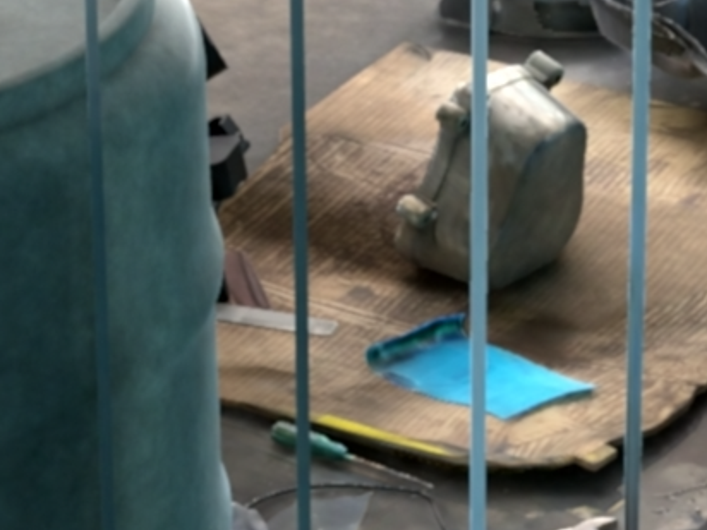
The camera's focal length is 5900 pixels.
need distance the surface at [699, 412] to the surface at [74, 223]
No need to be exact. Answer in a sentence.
The vector from the surface at [699, 412] to the surface at [74, 223] has a length of 3 feet.

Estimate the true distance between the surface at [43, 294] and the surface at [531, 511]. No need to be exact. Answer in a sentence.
The distance separating the surface at [43, 294] and the surface at [531, 511] is roughly 3 feet.

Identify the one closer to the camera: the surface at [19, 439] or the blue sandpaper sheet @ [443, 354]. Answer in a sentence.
Of the blue sandpaper sheet @ [443, 354] and the surface at [19, 439], the one nearer the lens is the surface at [19, 439].

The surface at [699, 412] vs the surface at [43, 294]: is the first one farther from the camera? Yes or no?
yes

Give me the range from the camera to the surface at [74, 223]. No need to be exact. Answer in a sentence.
From the look of it, the surface at [74, 223] is 11 feet from the camera.

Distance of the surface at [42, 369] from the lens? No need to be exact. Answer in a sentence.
Along the camera's viewing axis, the surface at [42, 369] is 11 feet out.

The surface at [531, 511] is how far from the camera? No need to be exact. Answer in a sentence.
The surface at [531, 511] appears at a camera distance of 14 feet.

